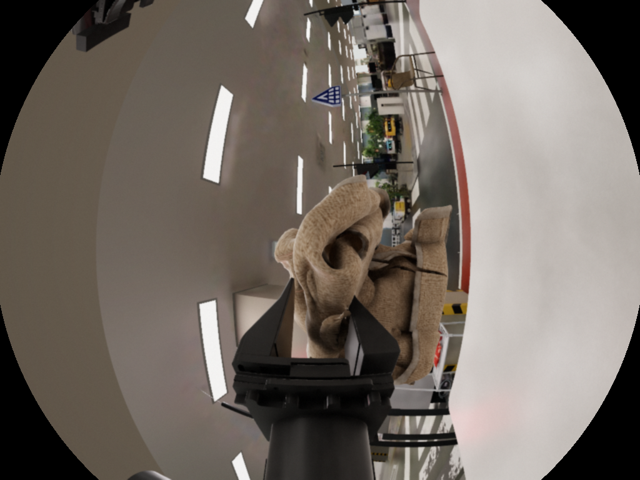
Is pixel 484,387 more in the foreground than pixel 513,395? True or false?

false

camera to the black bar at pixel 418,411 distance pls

about 1.33 metres

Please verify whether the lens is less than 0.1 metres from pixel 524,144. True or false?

false

